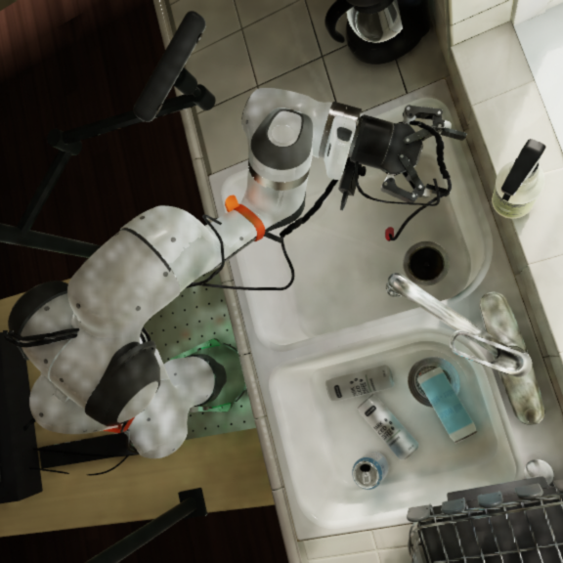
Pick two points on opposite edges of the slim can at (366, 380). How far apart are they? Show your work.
Physical size ≈ 15.8 cm
Opposite edges: (326, 391), (391, 375)
Apparent size = √((391 - 326)² + (391 - 375)²) = 67 px
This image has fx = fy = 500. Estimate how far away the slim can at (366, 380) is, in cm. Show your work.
Distance from the camera = focal length · physical size / apparent size = 500 · 15.8 / 67 = 117.9 cm
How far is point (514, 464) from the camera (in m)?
0.936
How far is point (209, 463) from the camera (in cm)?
132.0
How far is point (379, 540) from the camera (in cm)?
98.2
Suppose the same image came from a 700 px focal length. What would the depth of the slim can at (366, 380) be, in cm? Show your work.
Distance from the camera = focal length · physical size / apparent size = 700 · 15.8 / 67 = 165.1 cm
